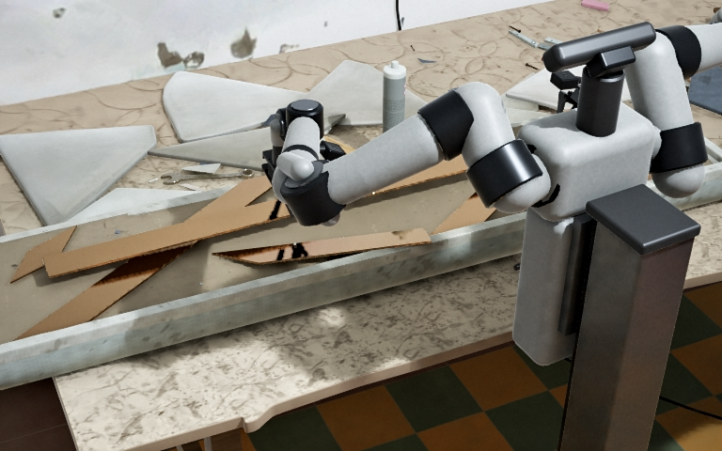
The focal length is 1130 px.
Operator: What depth does the camera see the long brown strip at [131, 243] at in metres? Number only.
Robot: 2.02
Operator: dist the silver wrench at [178, 178] to the pointed brown strip at [378, 241] in metres? Number only.
Robot: 0.54
Operator: The long brown strip at [131, 243] and the surface at [453, 342]: distance in metres? Number only.
Robot: 0.60
Operator: what is distance of the silver wrench at [178, 178] to the camera
Use metres. Number only.
Robot: 2.36
Operator: Of the pointed brown strip at [378, 241] and the surface at [448, 78], is the latter farther from the camera? True or false?
Robot: True
